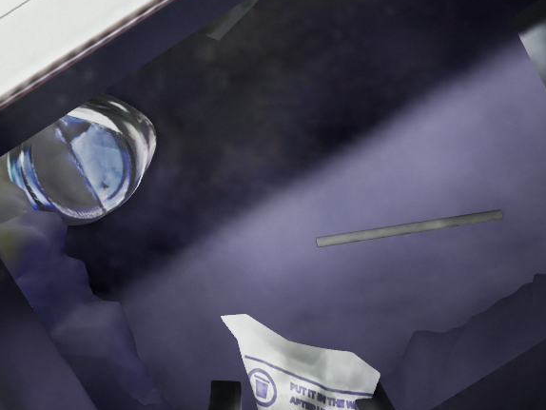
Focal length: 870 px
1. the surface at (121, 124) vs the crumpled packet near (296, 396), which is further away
the surface at (121, 124)
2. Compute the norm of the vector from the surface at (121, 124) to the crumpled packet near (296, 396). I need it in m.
around 0.397 m
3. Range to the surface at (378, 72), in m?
around 0.577 m
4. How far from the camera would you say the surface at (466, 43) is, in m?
around 0.573 m
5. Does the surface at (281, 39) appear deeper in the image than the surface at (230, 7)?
yes
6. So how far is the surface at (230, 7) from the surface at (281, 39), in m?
around 0.297 m
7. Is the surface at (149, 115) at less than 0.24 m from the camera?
no
